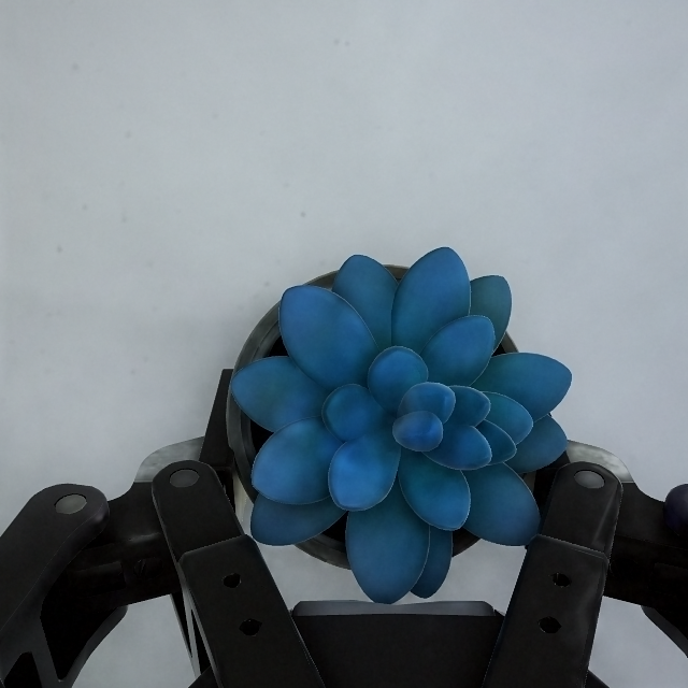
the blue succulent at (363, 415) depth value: 0.140 m
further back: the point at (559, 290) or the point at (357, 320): The point at (559, 290)
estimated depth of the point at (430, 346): 0.140 m
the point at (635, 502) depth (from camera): 0.138 m
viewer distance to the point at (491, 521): 0.135 m
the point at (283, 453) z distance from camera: 0.128 m
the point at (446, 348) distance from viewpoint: 0.138 m
